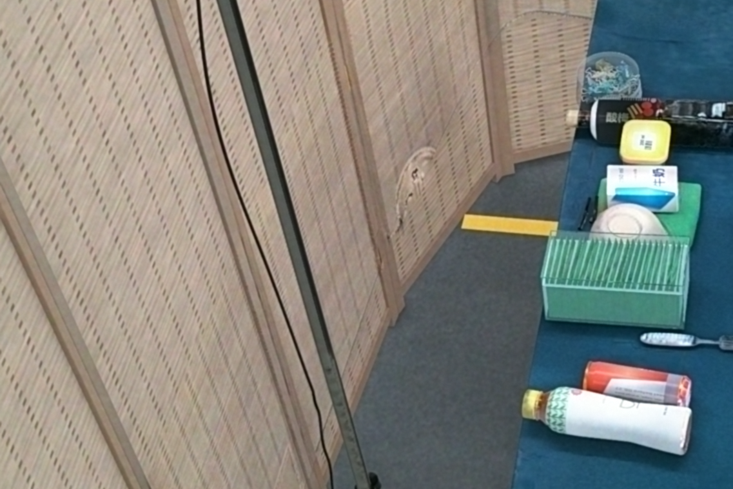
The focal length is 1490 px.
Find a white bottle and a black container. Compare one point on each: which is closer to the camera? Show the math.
White bottle: at (558, 413), depth ≈ 202.8 cm
Black container: at (609, 122), depth ≈ 241.8 cm
Depths: 202.8 < 241.8
Answer: white bottle
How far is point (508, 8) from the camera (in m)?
3.152
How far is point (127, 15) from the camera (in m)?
1.937
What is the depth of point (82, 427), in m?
1.861
